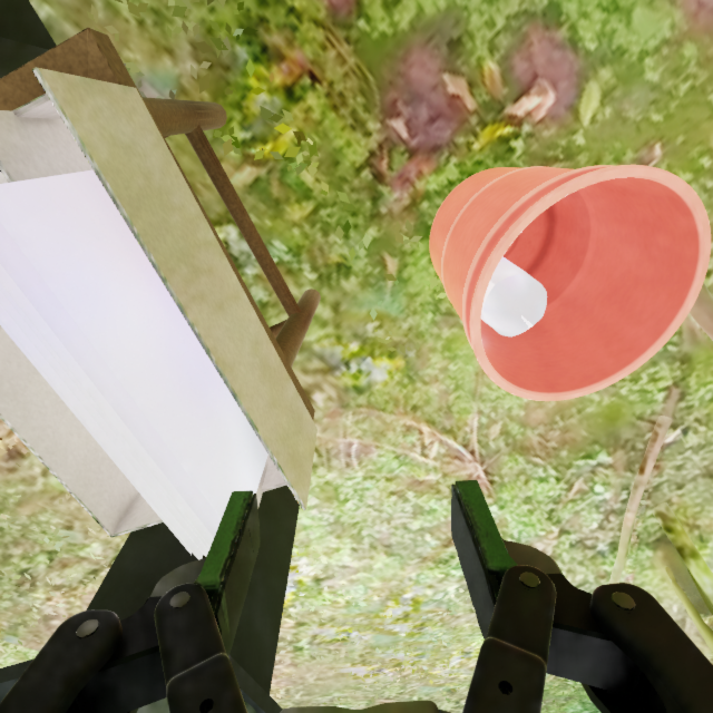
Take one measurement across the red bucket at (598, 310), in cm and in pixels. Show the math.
True size ≈ 27.7 cm
Edge pixels: (568, 169), (572, 398)
Apparent size = √((572 − 568)² + (398 − 169)²) = 229 px
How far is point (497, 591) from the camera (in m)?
0.105
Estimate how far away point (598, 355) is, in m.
0.582
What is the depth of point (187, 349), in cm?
23.0
